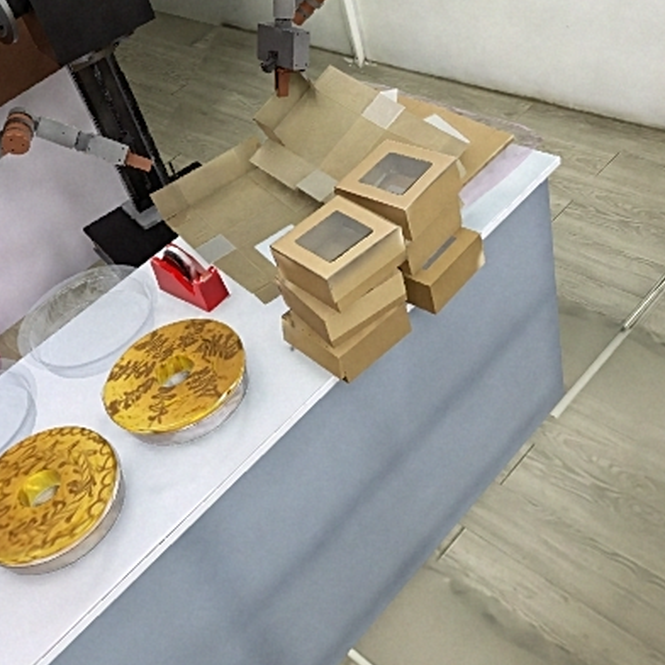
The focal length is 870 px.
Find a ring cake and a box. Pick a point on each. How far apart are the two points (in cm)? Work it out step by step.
Ring cake: pixel (145, 406), depth ≈ 154.5 cm
Box: pixel (377, 302), depth ≈ 152.7 cm
Offset in the image plane ≈ 45.3 cm
Depth offset = 154.5 − 152.7 = 1.8 cm
Total distance = √(offset in the image plane² + depth offset²) = √(45.3² + 1.8²) = 45.3 cm
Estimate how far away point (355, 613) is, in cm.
200.7
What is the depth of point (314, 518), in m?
1.741
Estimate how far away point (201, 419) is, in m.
1.506
